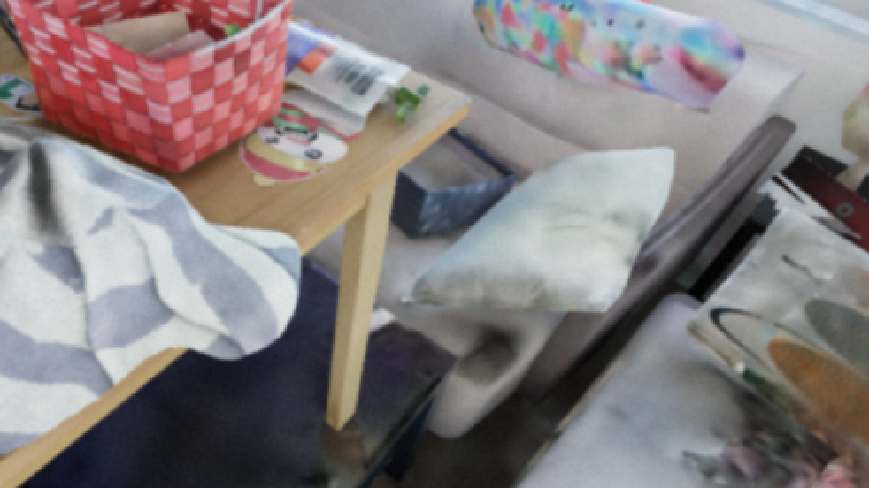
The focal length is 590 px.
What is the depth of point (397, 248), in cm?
119.8
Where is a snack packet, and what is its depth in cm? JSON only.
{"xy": [331, 61], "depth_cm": 47.9}
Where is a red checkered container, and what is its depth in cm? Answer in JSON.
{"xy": [170, 94], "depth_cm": 32.9}
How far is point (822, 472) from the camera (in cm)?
89.9
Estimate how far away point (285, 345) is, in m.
0.959
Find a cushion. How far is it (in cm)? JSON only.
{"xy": [822, 347], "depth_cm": 90.1}
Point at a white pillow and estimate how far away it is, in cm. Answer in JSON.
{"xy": [574, 266], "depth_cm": 96.9}
